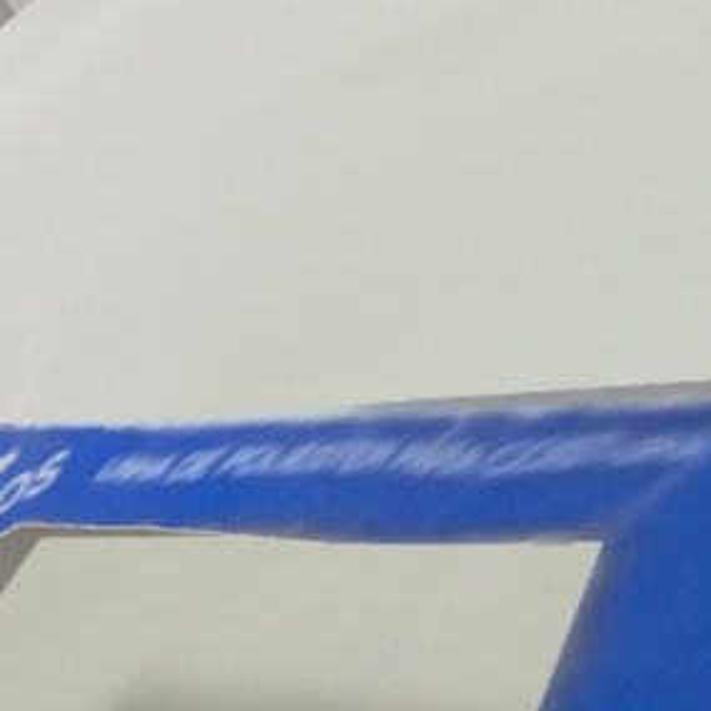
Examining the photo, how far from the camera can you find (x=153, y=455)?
0.721 feet

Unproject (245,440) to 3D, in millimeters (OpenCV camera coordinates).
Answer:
(-20, 16, 209)

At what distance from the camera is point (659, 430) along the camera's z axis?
163 mm

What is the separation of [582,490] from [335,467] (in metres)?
0.04

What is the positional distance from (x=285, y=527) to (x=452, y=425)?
0.03 meters

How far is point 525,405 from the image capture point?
181mm

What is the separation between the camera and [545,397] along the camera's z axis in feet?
0.59

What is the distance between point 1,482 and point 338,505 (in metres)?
0.09

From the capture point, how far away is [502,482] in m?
0.17

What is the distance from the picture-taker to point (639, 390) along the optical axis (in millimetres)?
172

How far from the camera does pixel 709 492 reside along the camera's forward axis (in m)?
0.15

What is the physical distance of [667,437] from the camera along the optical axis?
16.2 cm

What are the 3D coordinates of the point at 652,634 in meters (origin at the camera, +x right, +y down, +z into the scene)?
(0.034, 0.033, 0.137)

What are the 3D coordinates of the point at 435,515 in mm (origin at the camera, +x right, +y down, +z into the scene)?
(12, 23, 170)

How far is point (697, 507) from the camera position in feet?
0.49
